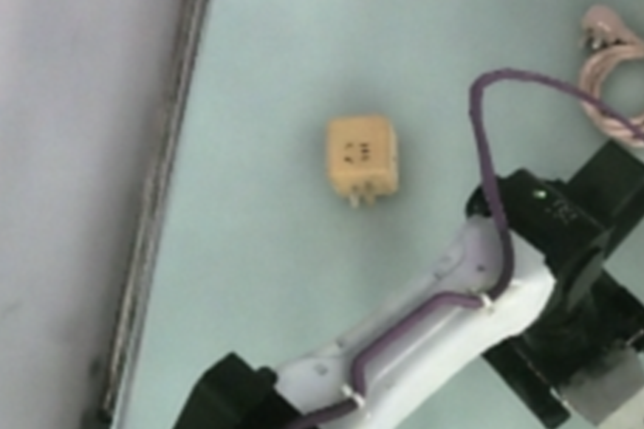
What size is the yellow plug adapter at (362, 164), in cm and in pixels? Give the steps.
Physical size: about 7.1 cm
Opposite edges: (362, 116), (362, 194)
Apparent size = 194 - 116 = 78 px
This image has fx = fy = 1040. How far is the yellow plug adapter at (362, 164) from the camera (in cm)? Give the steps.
Depth = focal length * physical size / apparent size = 1040 * 7.1 / 78 = 94.7 cm
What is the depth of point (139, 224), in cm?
107.3
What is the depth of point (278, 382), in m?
0.508
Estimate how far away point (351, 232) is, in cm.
98.7
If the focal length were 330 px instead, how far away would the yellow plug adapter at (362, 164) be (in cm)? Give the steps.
Depth = focal length * physical size / apparent size = 330 * 7.1 / 78 = 30.0 cm
